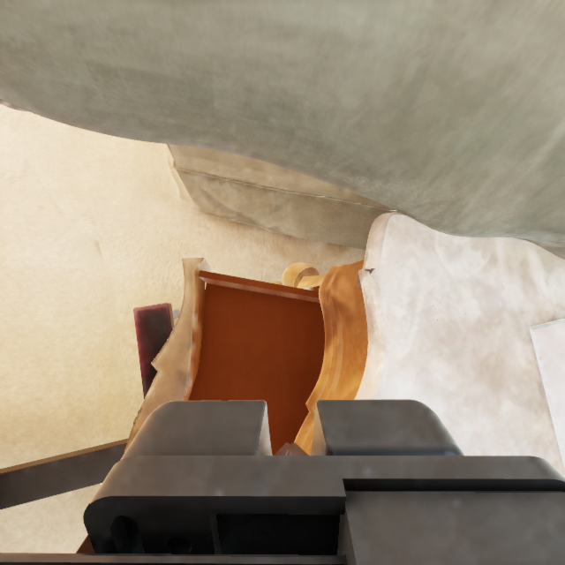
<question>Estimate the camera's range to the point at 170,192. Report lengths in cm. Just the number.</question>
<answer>71.1</answer>
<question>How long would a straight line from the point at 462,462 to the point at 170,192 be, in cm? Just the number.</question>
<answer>79.5</answer>
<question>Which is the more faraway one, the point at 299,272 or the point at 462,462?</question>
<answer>point at 299,272</answer>
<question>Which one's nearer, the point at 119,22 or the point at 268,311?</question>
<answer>point at 119,22</answer>
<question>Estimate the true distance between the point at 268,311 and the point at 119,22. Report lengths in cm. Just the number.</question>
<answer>32.9</answer>
